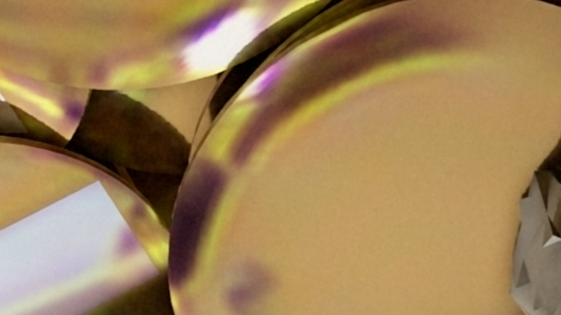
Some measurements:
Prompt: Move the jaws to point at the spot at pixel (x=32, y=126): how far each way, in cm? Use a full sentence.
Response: In the wrist camera view, aligning the jaws with the spot at pixel (x=32, y=126) takes a move of 2.1 centimetres left and 0.8 centimetres up.

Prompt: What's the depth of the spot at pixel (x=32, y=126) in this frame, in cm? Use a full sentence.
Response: In this image, the depth of the spot at pixel (x=32, y=126) is roughly 8.1 centimetres.

